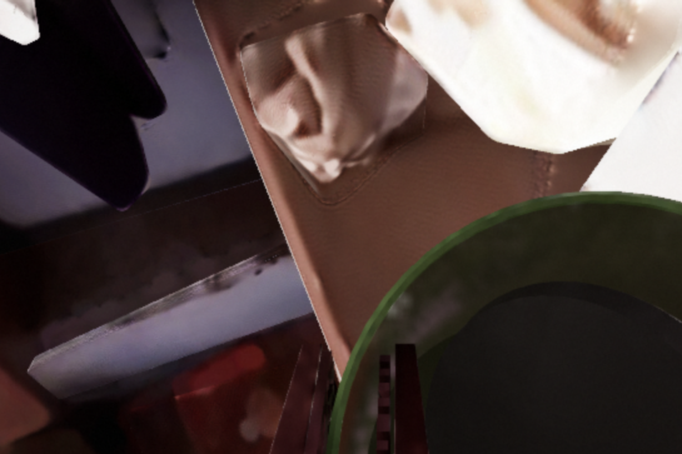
| the crumpled paper at column 351, row 70 L/R of the fingertips | left |
| range to the crumpled paper at column 351, row 70 (cm) | 27.5 |
